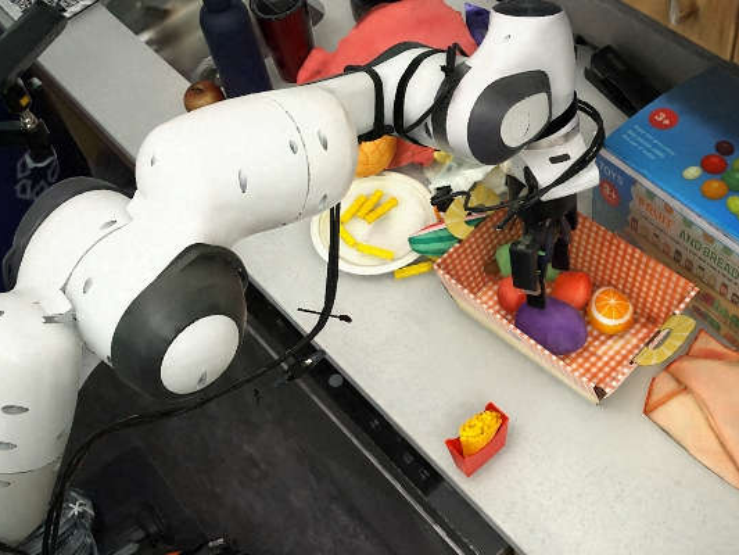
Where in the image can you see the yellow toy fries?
[488,421]

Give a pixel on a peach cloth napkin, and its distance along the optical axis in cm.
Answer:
(725, 415), 113.6 cm

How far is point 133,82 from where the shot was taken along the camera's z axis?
165.8cm

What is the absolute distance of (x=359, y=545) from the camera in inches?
80.74

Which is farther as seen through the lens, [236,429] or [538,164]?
[236,429]

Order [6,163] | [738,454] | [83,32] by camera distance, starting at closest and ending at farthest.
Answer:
1. [738,454]
2. [83,32]
3. [6,163]

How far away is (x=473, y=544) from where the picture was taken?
3.894 ft

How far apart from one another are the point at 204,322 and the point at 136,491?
0.668 m

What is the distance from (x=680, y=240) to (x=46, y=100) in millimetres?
1663

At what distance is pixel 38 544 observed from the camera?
4.140ft

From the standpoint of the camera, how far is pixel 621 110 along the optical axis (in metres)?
1.450

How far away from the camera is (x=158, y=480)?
131.3cm

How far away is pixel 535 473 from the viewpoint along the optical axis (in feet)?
3.798

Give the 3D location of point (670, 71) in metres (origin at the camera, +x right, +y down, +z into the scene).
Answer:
(0.426, -0.291, 1.415)

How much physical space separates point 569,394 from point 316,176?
0.548 metres

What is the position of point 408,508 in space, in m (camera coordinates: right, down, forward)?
(0.054, 0.321, 1.398)

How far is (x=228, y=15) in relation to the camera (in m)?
1.419

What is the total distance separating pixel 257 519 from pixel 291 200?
1461mm

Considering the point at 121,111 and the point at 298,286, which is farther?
the point at 121,111

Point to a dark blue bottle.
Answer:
(229, 50)
